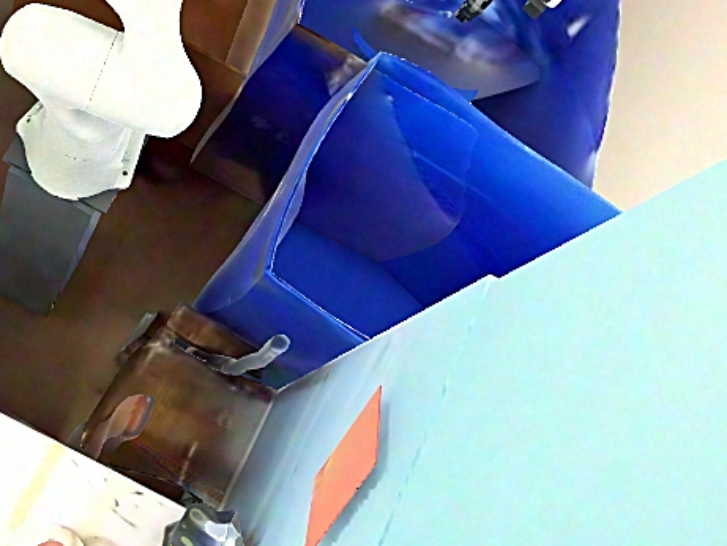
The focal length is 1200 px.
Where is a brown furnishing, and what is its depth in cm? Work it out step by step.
Pixel: (197, 414)
Opposite edges: (142, 474), (217, 323)
Size in the image = √((217 - 142)² + (474 - 323)²) = 169 px
True size ≈ 29.4 cm
Distance from the camera = focal length × true size / size in the image = 1200 × 29.4 / 169 = 208.8 cm
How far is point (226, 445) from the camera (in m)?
2.130
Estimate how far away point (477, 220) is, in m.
2.329
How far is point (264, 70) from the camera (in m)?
2.233
